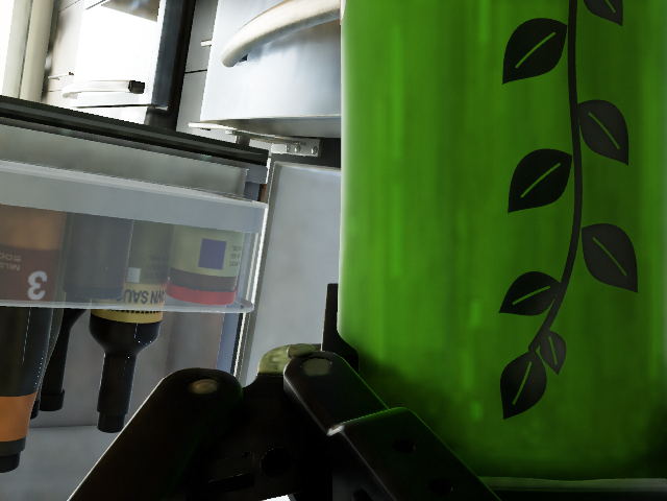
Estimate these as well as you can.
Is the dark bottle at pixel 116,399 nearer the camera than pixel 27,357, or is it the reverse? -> Pixel 27,357
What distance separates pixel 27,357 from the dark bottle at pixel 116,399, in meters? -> 0.123 meters
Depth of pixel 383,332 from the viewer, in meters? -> 0.122 meters
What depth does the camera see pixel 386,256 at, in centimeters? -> 12.1 centimeters
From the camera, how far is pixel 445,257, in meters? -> 0.112 meters
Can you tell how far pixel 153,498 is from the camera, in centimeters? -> 8.7 centimeters
